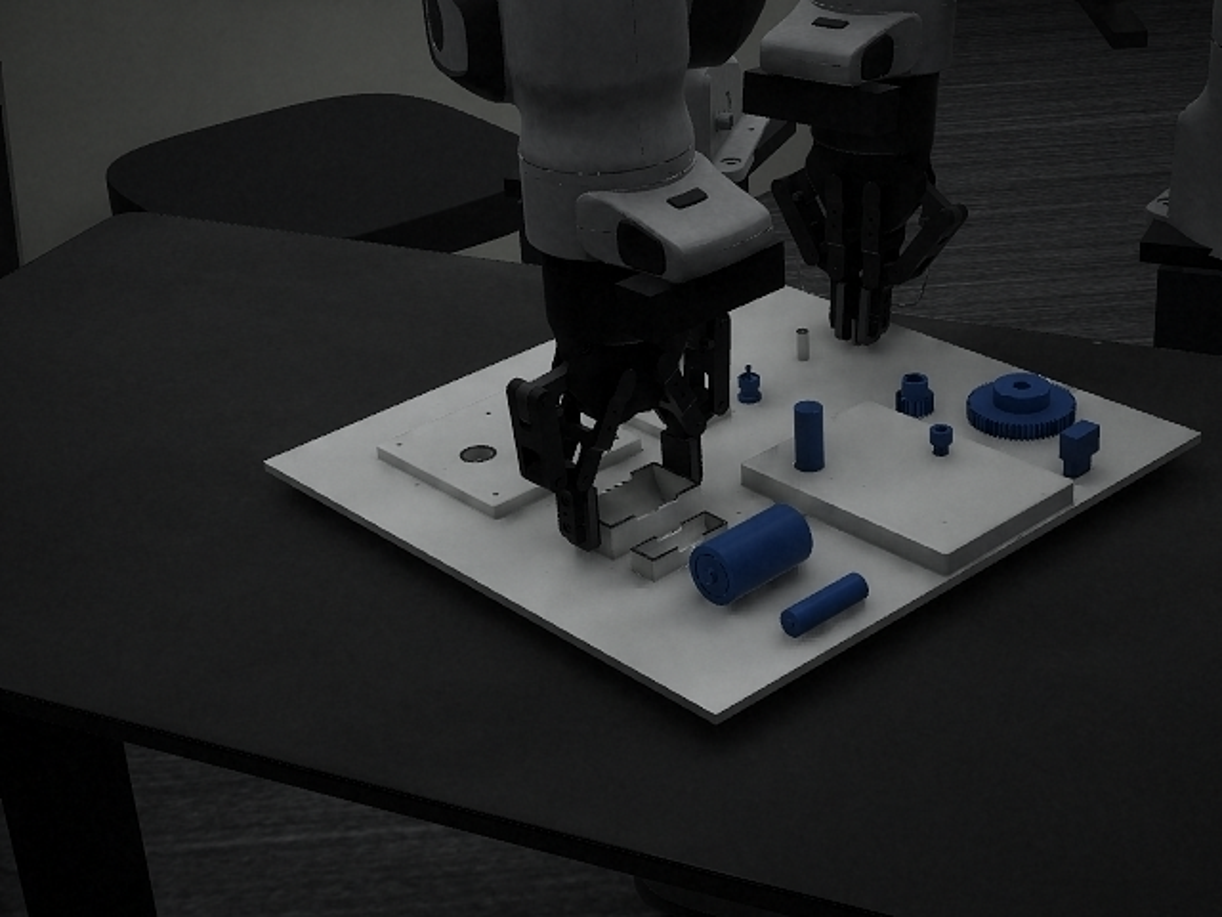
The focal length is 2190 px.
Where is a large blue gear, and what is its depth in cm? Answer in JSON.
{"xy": [1016, 411], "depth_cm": 125.8}
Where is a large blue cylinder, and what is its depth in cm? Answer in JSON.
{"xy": [768, 541], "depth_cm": 111.1}
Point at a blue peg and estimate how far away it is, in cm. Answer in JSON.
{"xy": [806, 409], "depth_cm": 119.1}
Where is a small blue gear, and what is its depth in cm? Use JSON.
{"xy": [919, 392], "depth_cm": 128.0}
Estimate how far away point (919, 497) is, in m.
1.171
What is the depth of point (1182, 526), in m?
1.198
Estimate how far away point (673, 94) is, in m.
1.058
